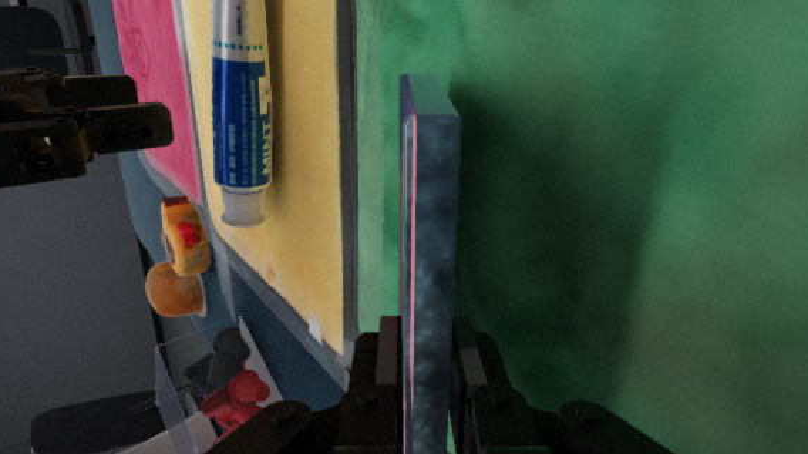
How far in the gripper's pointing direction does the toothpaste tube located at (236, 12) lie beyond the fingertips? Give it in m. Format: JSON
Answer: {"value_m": 0.19}
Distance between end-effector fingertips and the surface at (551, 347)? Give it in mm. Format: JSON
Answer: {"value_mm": 54}
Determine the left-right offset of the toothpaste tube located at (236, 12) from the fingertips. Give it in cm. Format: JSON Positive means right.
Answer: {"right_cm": -10}
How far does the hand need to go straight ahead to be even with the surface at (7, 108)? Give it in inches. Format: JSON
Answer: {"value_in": 4}
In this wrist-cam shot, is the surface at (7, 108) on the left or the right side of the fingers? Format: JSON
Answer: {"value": "left"}
